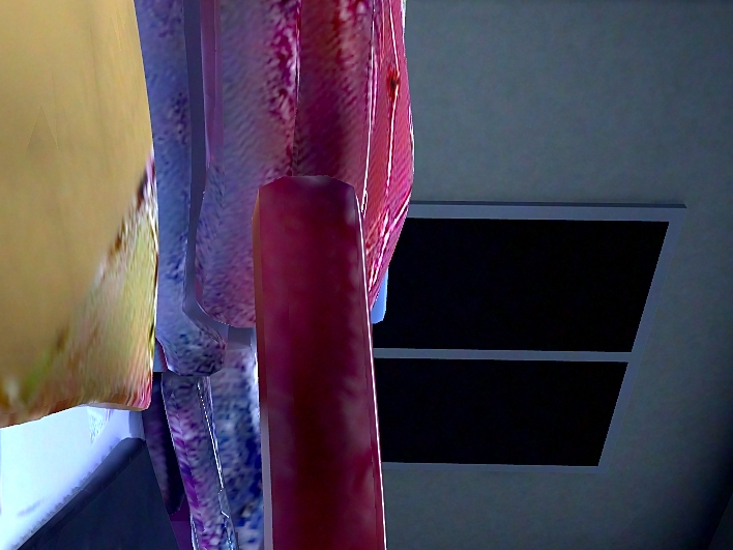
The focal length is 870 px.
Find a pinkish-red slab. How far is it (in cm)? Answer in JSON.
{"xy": [303, 380], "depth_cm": 18.8}
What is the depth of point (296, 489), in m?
0.18
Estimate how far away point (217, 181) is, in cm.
55.3
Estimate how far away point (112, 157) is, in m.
0.30
